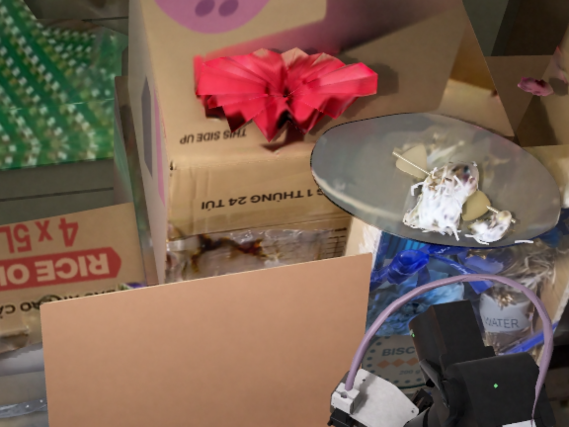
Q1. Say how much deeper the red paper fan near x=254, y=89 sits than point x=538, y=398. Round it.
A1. 0.4 metres, approximately.

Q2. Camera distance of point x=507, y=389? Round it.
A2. Point x=507, y=389 sits about 1.0 metres away.

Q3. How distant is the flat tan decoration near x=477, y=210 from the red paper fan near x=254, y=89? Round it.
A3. Around 0.3 metres.

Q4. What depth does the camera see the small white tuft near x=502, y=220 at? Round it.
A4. Roughly 1.3 metres from the viewpoint.

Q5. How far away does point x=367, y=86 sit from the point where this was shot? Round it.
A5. It's roughly 1.4 metres from the lens.

